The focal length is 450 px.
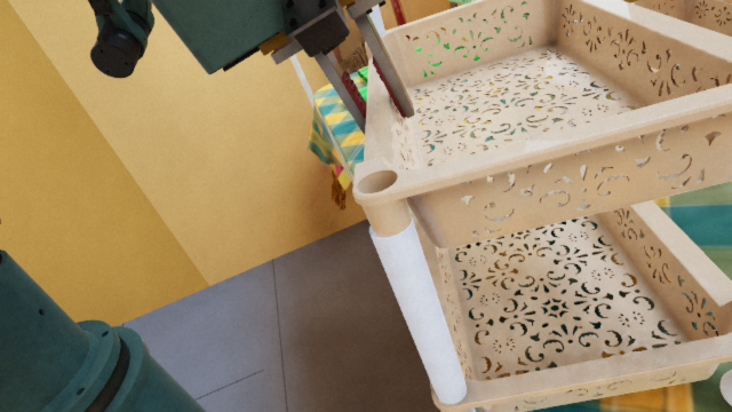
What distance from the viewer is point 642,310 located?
29.8cm

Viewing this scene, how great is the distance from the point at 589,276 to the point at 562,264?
0.073 ft

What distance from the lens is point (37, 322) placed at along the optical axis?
337 millimetres

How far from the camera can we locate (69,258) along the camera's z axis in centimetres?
153.0

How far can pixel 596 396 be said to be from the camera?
0.258 metres

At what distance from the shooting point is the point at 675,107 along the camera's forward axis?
15.1cm

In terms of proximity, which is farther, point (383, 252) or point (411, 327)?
point (411, 327)

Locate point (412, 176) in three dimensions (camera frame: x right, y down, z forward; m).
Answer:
(0.017, -0.011, 0.168)

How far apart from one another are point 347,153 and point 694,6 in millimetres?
542

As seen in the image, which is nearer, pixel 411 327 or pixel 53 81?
pixel 411 327

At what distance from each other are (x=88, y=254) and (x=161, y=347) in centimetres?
40.3

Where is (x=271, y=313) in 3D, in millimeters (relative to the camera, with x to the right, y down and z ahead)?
(-304, 344, 1465)

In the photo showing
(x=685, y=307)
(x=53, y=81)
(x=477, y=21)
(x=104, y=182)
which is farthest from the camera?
(x=104, y=182)

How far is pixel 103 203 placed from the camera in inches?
57.90

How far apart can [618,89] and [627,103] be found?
0.021 meters

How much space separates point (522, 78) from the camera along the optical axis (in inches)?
13.23

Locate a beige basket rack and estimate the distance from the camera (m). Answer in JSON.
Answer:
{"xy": [580, 157], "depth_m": 0.171}

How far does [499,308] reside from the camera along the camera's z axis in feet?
1.105
